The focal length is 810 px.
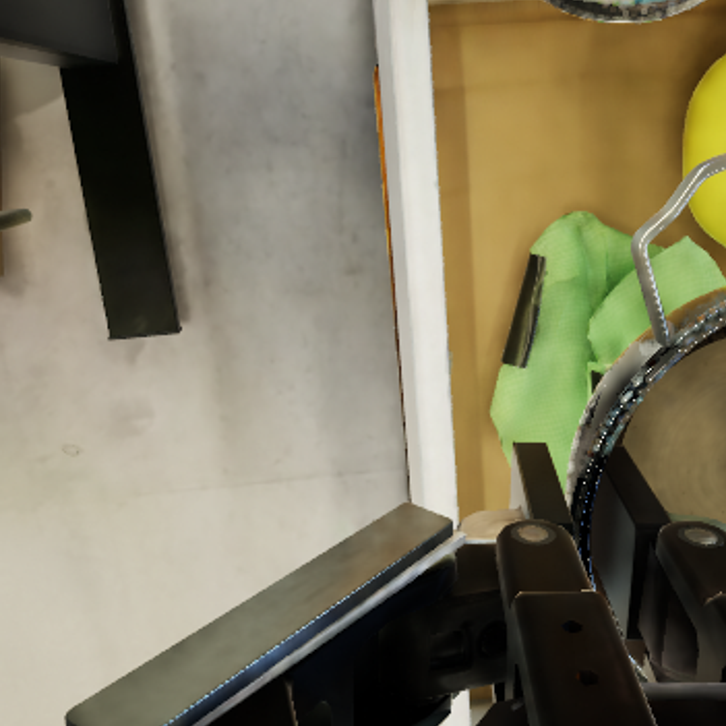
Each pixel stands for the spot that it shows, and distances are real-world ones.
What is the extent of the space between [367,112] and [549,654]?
75.6 centimetres

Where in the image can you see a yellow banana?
(724, 83)

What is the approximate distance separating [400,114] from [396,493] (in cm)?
68.9

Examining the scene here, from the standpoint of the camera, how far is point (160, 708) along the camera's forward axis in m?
0.08

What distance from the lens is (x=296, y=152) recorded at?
80.3 cm

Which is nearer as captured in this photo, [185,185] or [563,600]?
[563,600]

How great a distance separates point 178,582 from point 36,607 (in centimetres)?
16.0

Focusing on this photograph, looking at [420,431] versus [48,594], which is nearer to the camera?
[420,431]

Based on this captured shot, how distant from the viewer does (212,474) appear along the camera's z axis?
0.90 metres

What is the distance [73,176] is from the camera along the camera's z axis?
812 millimetres

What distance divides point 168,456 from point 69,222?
264 mm

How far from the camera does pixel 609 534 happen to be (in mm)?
148

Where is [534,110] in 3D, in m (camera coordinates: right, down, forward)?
(0.071, -0.104, 0.324)

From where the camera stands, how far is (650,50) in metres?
0.32

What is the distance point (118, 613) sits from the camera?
953 mm

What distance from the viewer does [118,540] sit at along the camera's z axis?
92.6cm

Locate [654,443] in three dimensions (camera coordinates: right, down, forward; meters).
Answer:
(0.064, 0.017, 0.173)
